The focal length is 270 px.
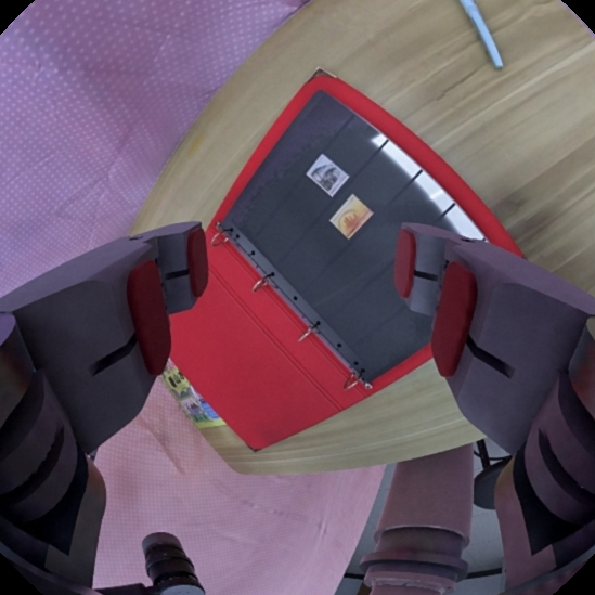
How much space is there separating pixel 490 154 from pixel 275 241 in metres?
0.25

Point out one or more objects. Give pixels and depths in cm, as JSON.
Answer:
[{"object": "light blue pen", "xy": [495, 61], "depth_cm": 13.7}, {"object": "yellow picture book", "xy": [204, 410], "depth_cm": 52.6}]

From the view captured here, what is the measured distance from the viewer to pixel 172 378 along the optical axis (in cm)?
54.5

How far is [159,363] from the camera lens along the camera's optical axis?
2.65 inches

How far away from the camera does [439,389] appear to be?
28.8cm

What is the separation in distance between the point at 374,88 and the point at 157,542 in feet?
2.27

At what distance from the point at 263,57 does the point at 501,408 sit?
1.270 ft

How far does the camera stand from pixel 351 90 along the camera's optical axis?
0.22 metres

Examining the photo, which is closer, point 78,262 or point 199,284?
point 78,262

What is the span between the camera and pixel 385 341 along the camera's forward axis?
29.2 cm

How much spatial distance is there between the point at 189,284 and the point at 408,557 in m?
0.39

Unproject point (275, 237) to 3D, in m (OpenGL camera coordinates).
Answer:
(-0.025, 0.069, -0.310)

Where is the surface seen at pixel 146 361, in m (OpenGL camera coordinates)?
(-0.039, -0.017, -0.062)

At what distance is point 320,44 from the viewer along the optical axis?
0.21 m

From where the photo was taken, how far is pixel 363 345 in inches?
11.99

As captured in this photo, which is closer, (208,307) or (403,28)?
(403,28)

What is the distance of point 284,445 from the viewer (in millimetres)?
456

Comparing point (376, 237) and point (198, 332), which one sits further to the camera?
point (198, 332)
